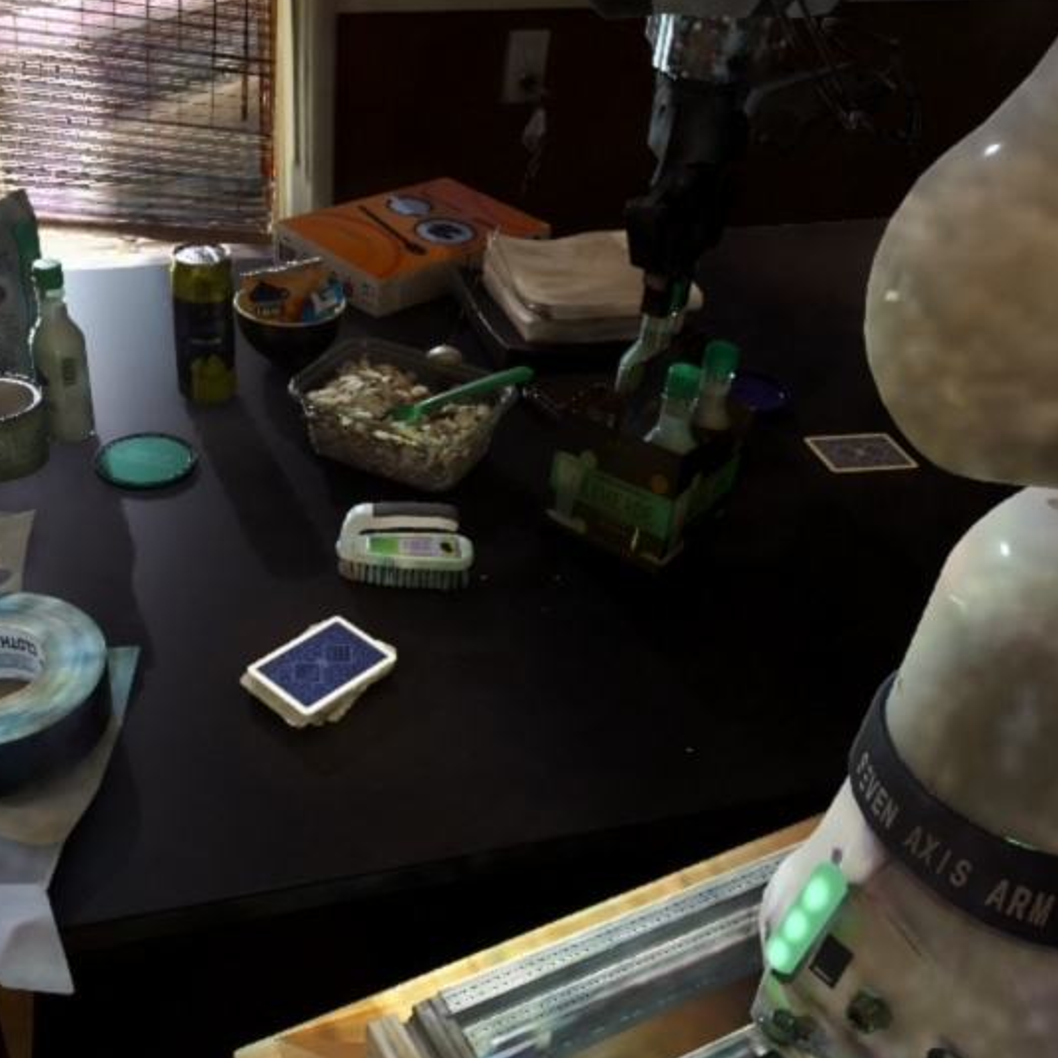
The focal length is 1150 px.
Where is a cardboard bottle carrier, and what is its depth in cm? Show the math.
Location: (605, 494)
Edge pixels: (600, 384), (697, 541)
Size in pixels = sqrt((697 - 600)^2 + (541 - 384)^2) = 185 px
True size: about 15.5 cm
Distance from the camera = focal length * true size / size in pixels = 1150 * 15.5 / 185 = 96.4 cm
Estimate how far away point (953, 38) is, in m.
2.090
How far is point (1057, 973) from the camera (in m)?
0.426
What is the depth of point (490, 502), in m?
1.017
